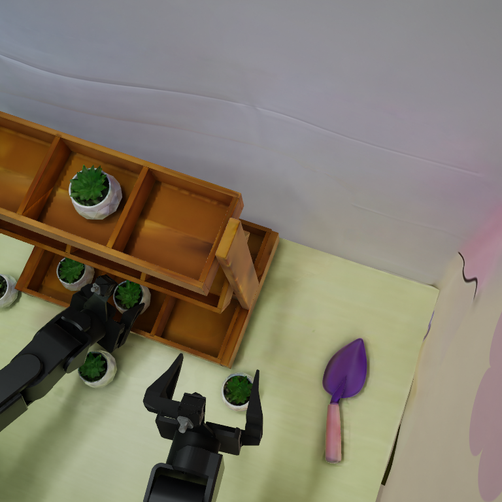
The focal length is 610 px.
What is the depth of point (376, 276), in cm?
112.2
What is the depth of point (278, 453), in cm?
104.8
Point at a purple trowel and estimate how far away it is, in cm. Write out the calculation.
Pixel: (347, 383)
Edges: (325, 439), (355, 339)
Apparent size = √((355 - 325)² + (439 - 339)²) = 104 px
Physical size ≈ 17.8 cm
Depth = focal length × physical size / apparent size = 610 × 17.8 / 104 = 104.4 cm
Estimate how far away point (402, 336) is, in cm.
108.9
